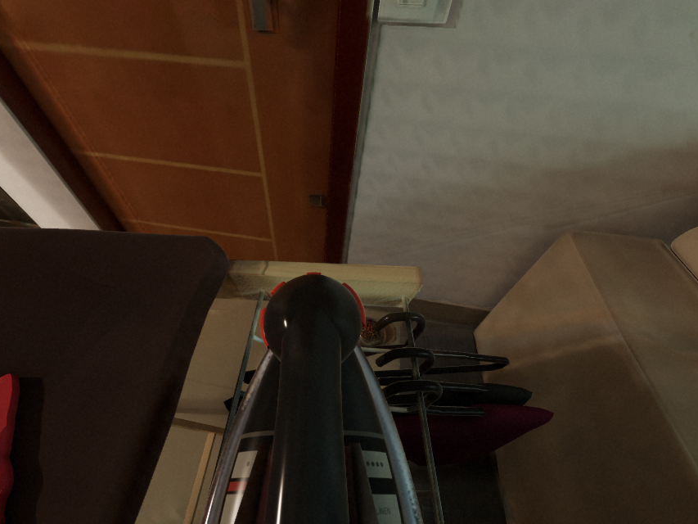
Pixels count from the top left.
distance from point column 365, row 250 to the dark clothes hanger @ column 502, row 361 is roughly 68.2cm
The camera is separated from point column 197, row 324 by 23.6cm.
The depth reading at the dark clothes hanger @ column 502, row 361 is 43.4cm.
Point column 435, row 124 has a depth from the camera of 71.0cm.
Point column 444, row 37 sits 58.3cm from the camera.
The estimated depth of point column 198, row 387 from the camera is 103.5cm.
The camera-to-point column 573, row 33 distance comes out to 57.0cm.
